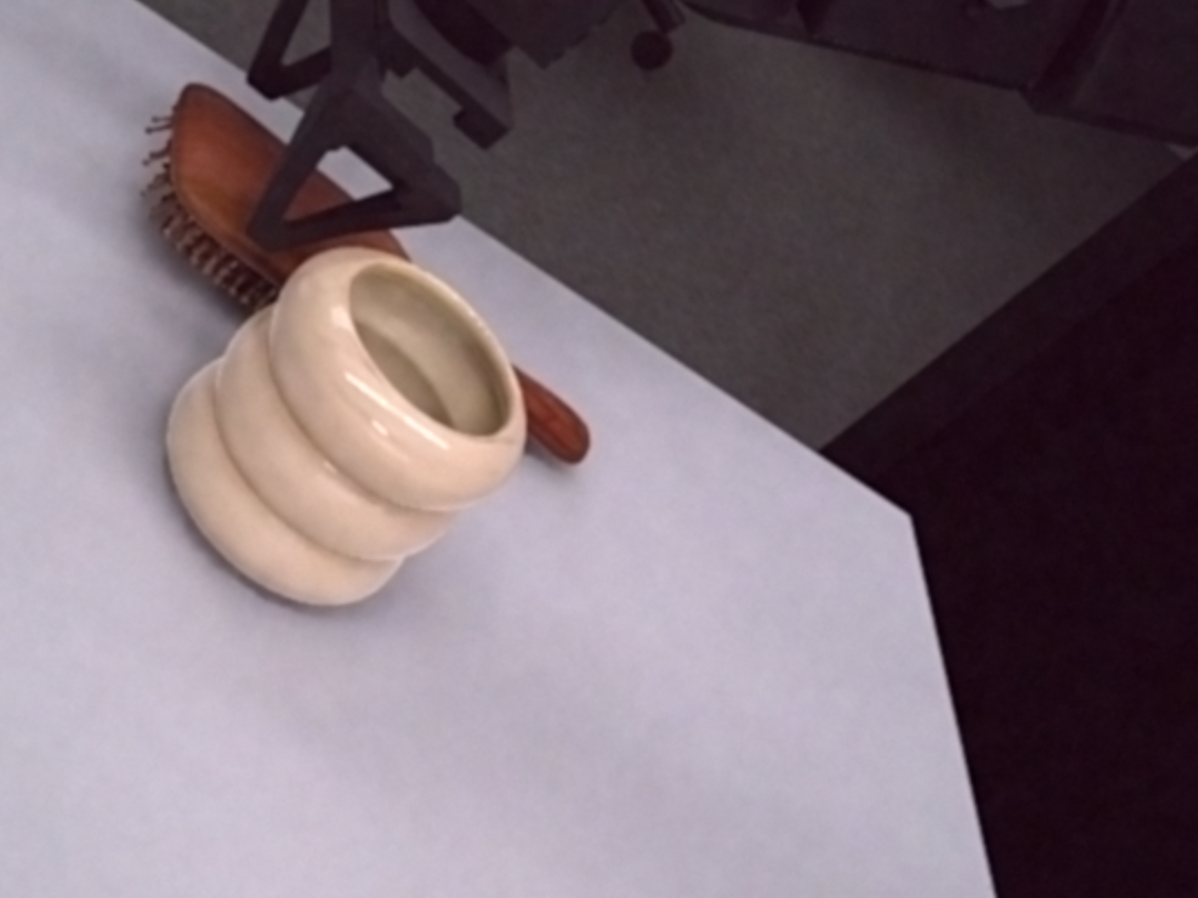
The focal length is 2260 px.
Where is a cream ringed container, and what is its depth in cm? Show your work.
Position in the image: (341, 428)
Edges: (223, 554), (469, 307)
Apparent size = √((469 − 223)² + (554 − 307)²) = 349 px
Actual size ≈ 12.8 cm
Depth = focal length × actual size ÷ apparent size = 2260 × 12.8 ÷ 349 = 82.9 cm
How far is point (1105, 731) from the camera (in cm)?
235.7
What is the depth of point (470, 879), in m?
0.806
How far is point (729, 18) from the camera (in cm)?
82.1
